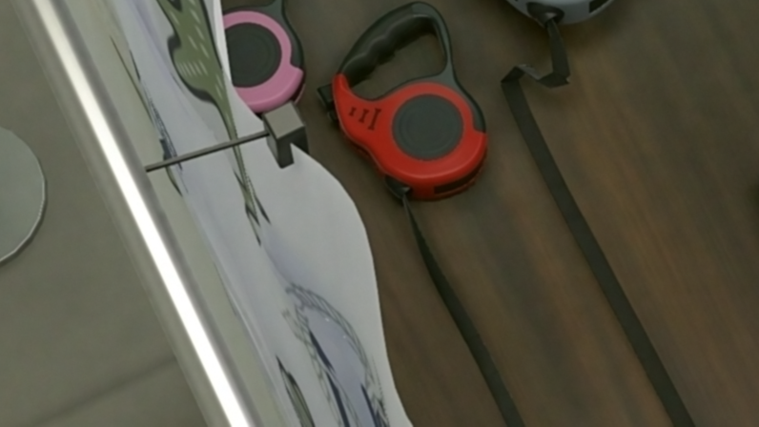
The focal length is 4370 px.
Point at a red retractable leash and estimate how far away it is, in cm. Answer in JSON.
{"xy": [418, 116], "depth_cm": 275.3}
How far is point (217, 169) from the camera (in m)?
2.08
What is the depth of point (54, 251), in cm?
355.6
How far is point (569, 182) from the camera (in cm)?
276.7
